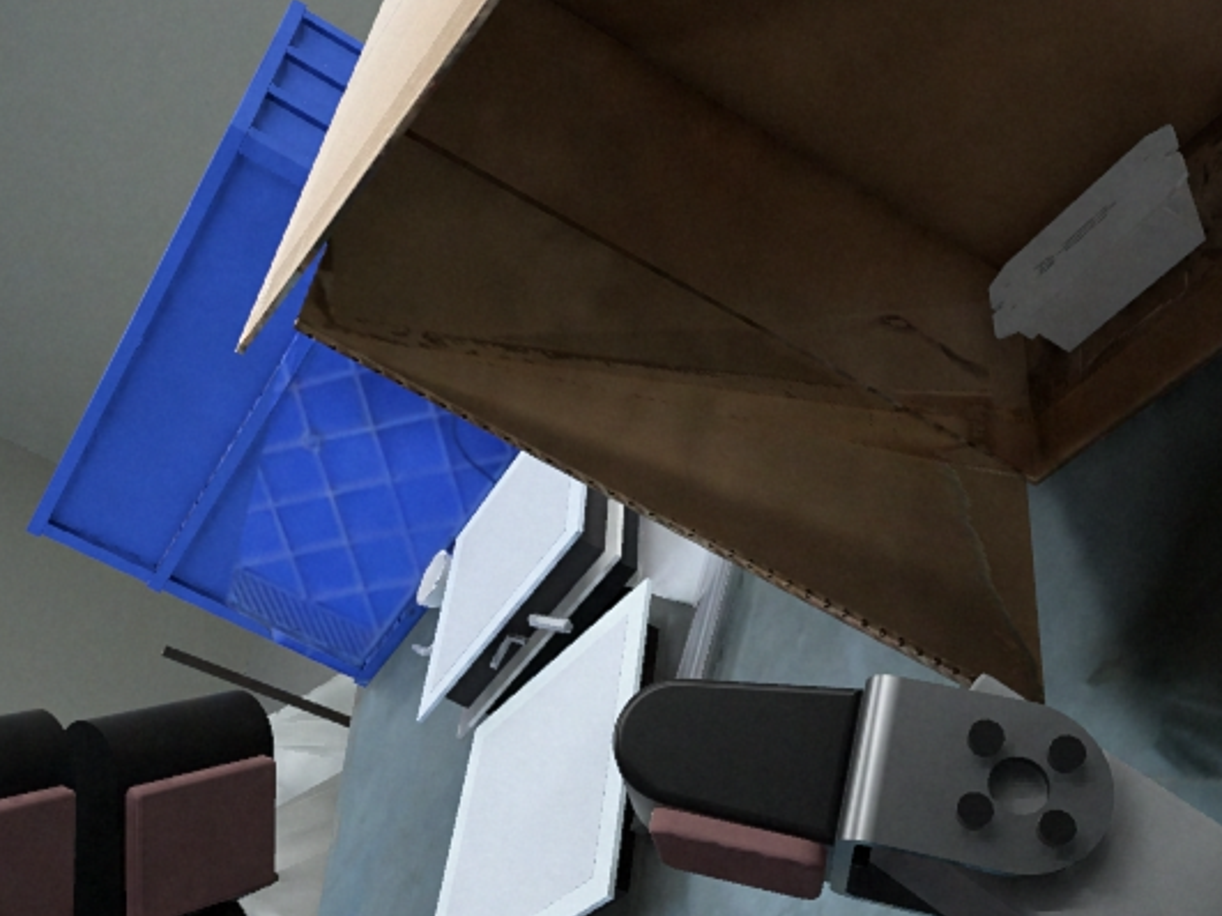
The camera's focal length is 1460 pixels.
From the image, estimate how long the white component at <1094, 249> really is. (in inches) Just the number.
3.0
